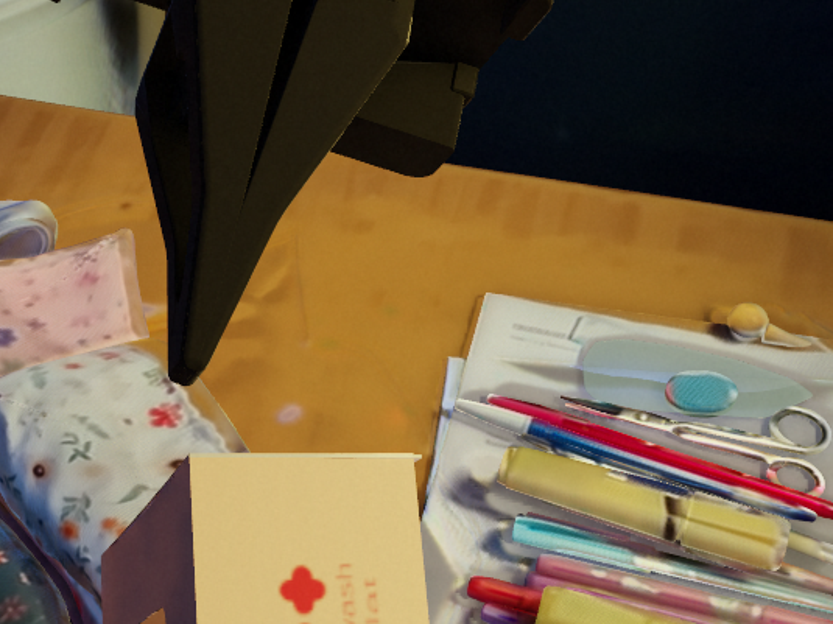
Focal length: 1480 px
**How far does the yellow highlighter @ [709, 532] extend at its longest?**
116 millimeters

**how far is the light teal pen @ [640, 554] from the red pen @ [553, 419] in real life**
79 millimeters

**In this image, is the yellow highlighter @ [709, 532] narrower than 10 millimeters?**
no

**distance from camera to the red pen @ [553, 419]?**
656 millimeters

